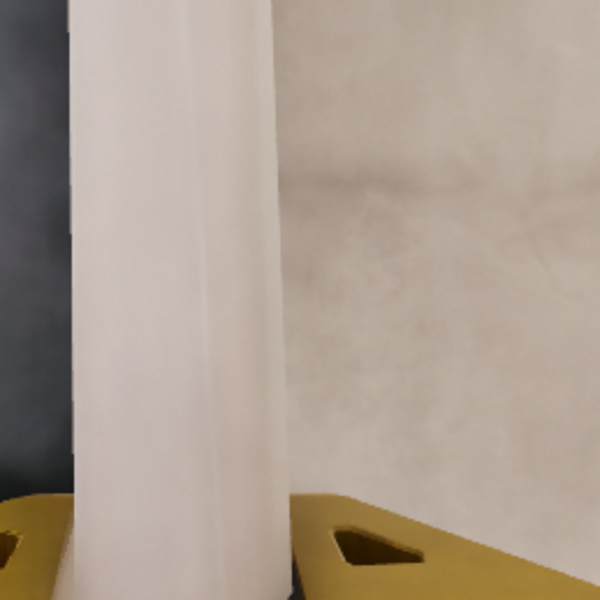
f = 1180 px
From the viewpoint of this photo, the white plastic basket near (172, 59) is 70 mm away.
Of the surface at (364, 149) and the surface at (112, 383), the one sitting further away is the surface at (364, 149).
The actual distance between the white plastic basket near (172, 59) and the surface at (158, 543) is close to 28 mm.
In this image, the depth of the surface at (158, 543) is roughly 69 mm.
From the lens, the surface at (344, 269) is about 210 mm away.
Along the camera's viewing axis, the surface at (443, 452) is 212 mm out.
